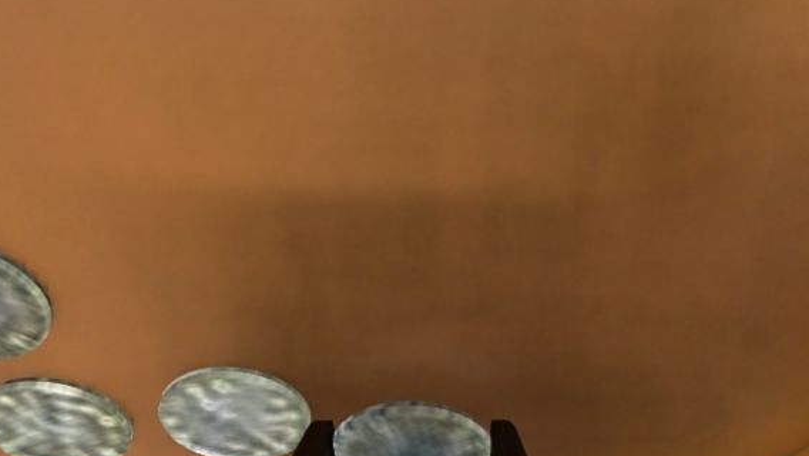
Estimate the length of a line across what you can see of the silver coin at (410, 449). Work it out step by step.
Real size ≈ 2.4 cm
Opposite edges: (334, 449), (489, 449)
Apparent size = 489 - 334 = 155 px
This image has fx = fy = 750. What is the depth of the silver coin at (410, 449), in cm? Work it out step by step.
Depth = focal length × real size / apparent size = 750 × 2.4 / 155 = 11.6 cm
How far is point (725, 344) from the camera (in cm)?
11.8
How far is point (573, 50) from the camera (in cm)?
8.6
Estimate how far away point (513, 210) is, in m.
0.10
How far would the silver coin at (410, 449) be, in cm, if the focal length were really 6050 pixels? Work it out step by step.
Depth = focal length × real size / apparent size = 6050 × 2.4 / 155 = 93.7 cm
